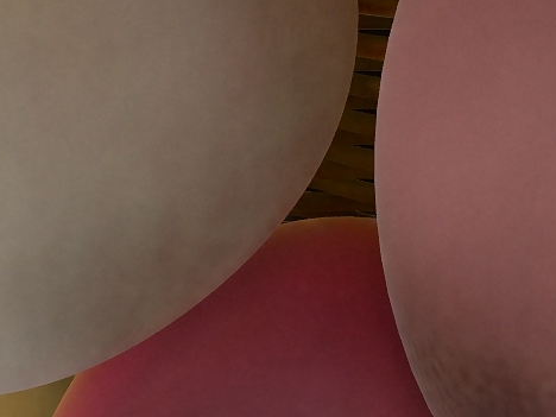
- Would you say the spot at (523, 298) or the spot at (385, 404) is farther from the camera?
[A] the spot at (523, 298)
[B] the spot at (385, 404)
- [B] the spot at (385, 404)
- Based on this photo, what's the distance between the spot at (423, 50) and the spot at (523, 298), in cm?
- 1.9 cm
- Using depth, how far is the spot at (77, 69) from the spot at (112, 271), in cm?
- 1.9 cm
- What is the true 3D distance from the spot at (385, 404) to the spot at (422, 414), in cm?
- 0.4 cm
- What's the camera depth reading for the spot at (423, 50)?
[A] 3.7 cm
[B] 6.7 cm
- [B] 6.7 cm
